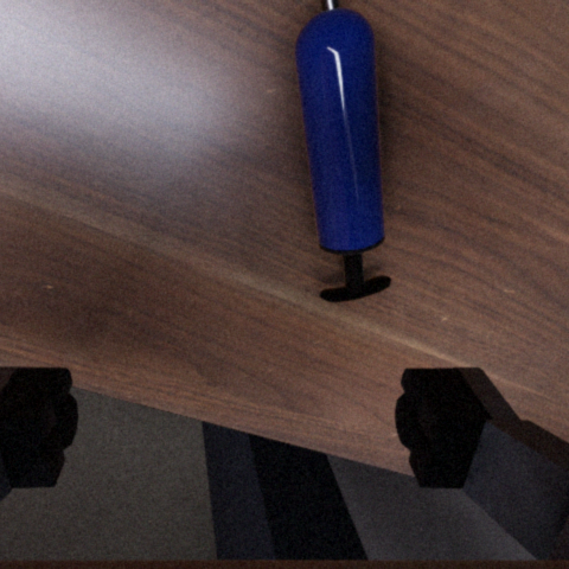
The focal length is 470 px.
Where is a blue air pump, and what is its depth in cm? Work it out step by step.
Location: (341, 198)
Endpoints: (332, 9), (351, 300)
Apparent span = √((351 - 332)² + (300 - 9)²) = 292 px
Real span ≈ 14.8 cm
Depth = focal length · real span / apparent span = 470 · 14.8 / 292 = 23.8 cm
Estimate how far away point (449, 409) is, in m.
0.09
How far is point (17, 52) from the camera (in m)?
0.21
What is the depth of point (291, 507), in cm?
61.8
